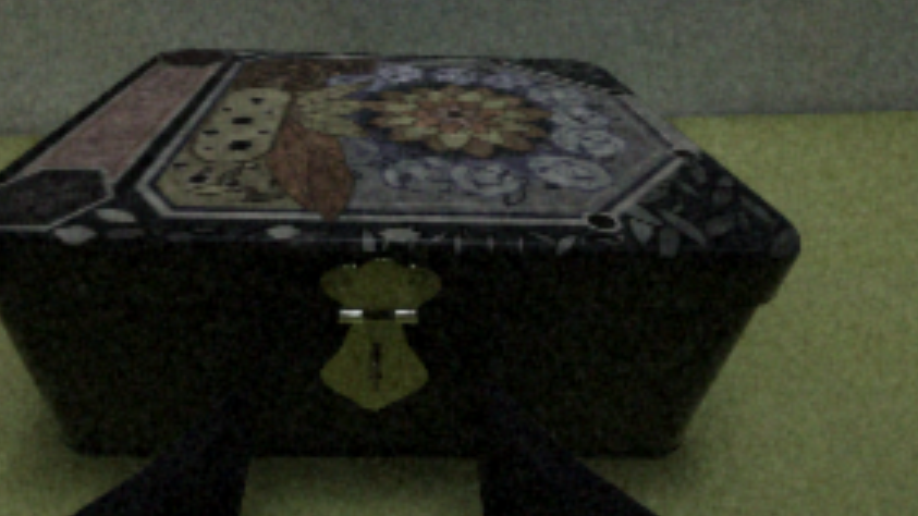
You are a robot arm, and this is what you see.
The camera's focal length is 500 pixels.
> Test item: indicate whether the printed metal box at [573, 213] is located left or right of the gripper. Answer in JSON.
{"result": "right"}
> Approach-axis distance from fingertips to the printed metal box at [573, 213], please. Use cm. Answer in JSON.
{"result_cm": 0.9}
